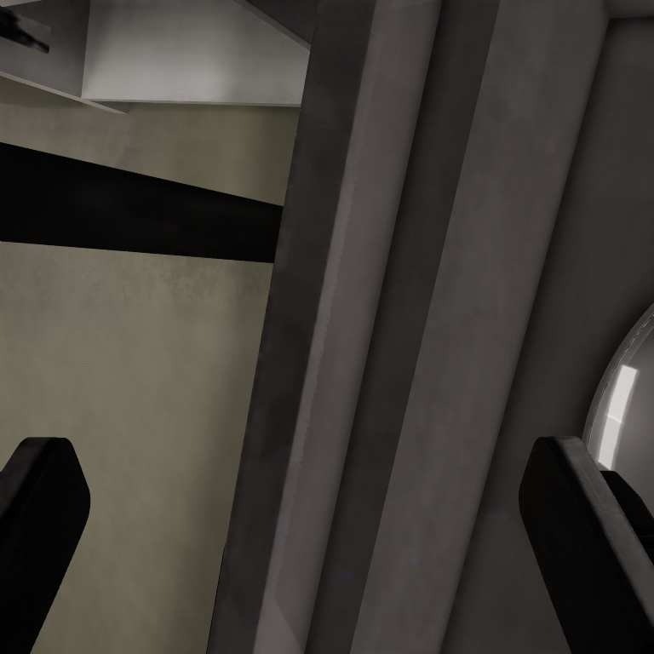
Q: Before grasping point 172,209, does the gripper need to go left? (Y/N)
A: Y
Q: Please report the distance between the fingertips and point 390,289. Report lengths in centimeters.
A: 5.5 centimetres
Q: Tell me the along-axis distance from the gripper's tips to point 172,209. Report lengths in centimeters.
A: 24.3 centimetres
Q: how far do the fingers have to go forward to get to point 336,431
Report lengths in centimeters.
A: 2.9 centimetres
